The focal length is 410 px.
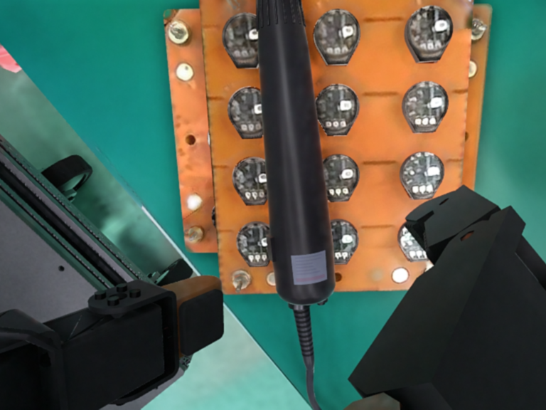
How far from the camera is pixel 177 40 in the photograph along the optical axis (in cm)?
24.4

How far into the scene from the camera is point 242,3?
0.223 meters

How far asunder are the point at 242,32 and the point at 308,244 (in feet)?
0.398

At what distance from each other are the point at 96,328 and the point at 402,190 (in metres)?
0.181

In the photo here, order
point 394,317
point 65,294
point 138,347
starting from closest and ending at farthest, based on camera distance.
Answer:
1. point 394,317
2. point 138,347
3. point 65,294

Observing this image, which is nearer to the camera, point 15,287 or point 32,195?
point 15,287

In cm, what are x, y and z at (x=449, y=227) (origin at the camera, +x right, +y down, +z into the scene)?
(4.7, 0.6, 10.5)

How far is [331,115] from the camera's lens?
232mm

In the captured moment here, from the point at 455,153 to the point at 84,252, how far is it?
0.703 meters

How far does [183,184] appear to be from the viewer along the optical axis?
265 millimetres

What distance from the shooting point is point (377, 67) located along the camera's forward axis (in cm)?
22.7

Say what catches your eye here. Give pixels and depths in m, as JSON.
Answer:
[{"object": "red stool", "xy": [0, 57], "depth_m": 0.847}, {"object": "black screwdriver cable", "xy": [303, 331], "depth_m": 0.240}, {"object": "black electric screwdriver", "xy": [286, 167], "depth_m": 0.213}, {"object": "round circuit board assembly", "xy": [337, 30], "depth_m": 0.221}]

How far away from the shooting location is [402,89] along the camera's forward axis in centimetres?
22.9

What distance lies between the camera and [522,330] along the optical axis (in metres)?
0.067

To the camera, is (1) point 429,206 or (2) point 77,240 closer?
(1) point 429,206

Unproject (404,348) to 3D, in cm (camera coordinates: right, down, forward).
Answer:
(2.1, 2.3, 6.4)

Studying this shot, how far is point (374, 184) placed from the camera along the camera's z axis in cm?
24.3

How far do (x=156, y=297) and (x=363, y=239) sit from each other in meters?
0.143
